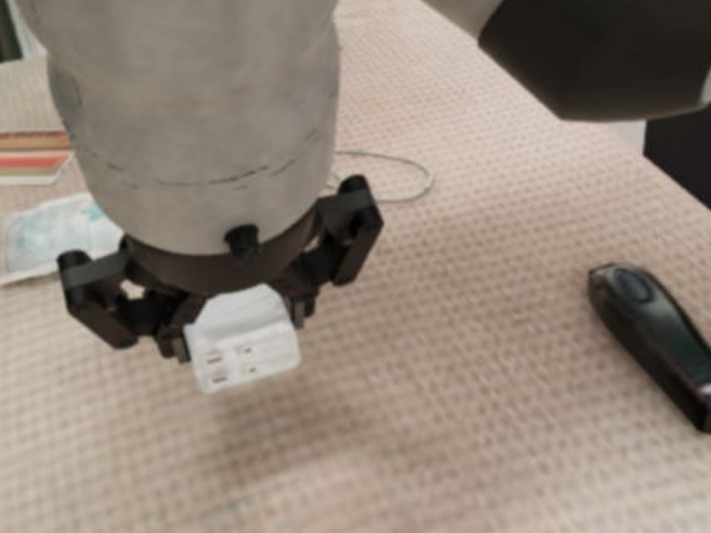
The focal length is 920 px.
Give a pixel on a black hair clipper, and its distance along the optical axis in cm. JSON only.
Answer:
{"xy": [703, 368], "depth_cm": 45.5}

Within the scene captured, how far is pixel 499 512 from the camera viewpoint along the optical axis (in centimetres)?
42.6

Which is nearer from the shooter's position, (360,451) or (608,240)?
(360,451)

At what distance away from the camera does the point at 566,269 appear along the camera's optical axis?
0.565 meters

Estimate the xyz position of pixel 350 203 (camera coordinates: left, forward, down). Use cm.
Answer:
(0.2, 39.0, -2.7)

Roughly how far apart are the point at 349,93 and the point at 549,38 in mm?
588

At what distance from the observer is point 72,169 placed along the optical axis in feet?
2.396

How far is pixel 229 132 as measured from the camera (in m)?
0.245

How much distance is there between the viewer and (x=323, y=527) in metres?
0.429

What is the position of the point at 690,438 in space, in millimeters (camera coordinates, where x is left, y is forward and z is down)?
(-162, 451, 83)

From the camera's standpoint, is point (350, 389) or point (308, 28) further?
point (350, 389)

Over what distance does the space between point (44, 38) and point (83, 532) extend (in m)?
0.291

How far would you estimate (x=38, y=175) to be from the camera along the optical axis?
2.376 ft

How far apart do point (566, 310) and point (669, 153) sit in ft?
1.277

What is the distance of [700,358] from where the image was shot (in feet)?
1.510

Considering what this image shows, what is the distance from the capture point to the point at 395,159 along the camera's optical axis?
692 millimetres

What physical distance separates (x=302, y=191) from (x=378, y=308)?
268mm

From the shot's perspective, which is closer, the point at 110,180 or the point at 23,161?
the point at 110,180
